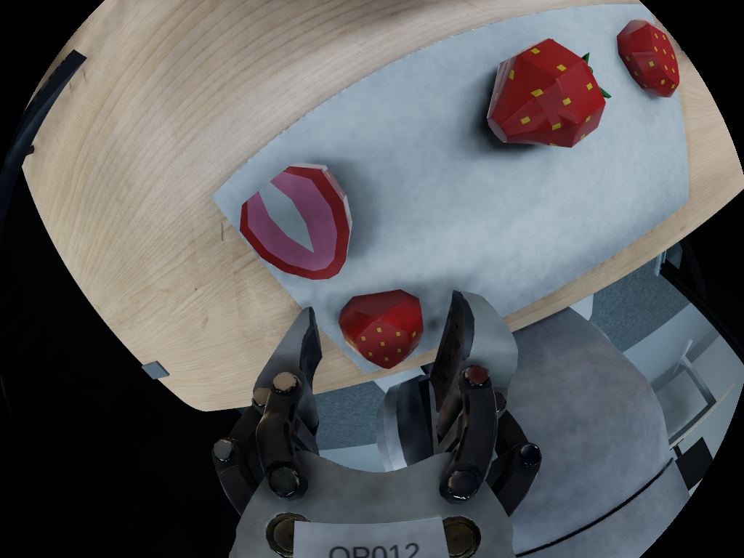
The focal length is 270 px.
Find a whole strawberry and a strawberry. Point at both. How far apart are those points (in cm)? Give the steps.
Whole strawberry: at (546, 82), depth ≈ 4.9 cm
Strawberry: at (381, 344), depth ≈ 12.1 cm
Difference across the image ≈ 9.7 cm
Depth difference = 12.1 − 4.9 = 7.2 cm
Distance = √(difference across the image² + depth difference²) = √(9.7² + 7.2²) = 12.1 cm
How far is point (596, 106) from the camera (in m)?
0.048
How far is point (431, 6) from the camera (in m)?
0.066
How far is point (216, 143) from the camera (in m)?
0.098
